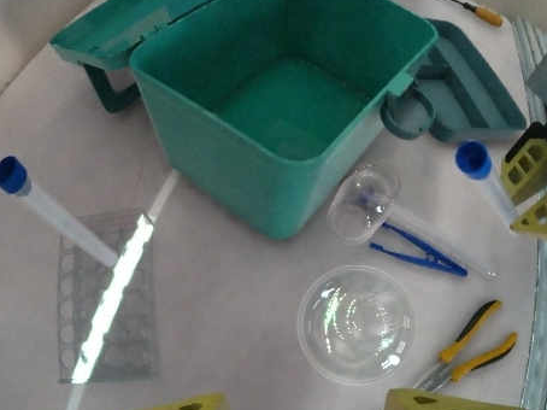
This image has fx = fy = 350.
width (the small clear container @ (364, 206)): 0.043 meters
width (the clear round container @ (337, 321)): 0.085 meters
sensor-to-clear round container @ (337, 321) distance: 0.223 meters
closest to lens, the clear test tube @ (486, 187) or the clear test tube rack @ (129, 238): The clear test tube
